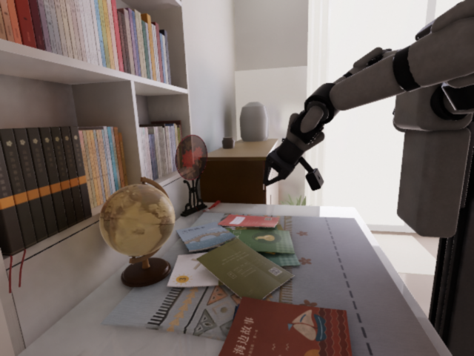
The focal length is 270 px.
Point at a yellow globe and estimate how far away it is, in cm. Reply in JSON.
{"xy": [127, 211], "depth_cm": 64.9}
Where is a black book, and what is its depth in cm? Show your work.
Position in the image: (25, 156)
Endpoints: (18, 128), (42, 240)
Span in pixels = √((42 - 18)² + (240 - 128)²) = 115 px
Actual span ≈ 23.3 cm
Distance from the camera = focal length · actual span / span in pixels = 270 · 23.3 / 115 = 54.7 cm
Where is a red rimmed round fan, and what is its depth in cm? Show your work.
Position in the image: (191, 158)
Endpoints: (181, 176), (201, 138)
Span in pixels = √((201 - 181)² + (176 - 138)²) = 43 px
Actual span ≈ 20.8 cm
Distance from the camera = focal length · actual span / span in pixels = 270 · 20.8 / 43 = 130.6 cm
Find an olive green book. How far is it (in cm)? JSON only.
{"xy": [224, 260], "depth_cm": 76.2}
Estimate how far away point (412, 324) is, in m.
0.55
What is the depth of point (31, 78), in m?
0.77
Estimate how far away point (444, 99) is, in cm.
59.4
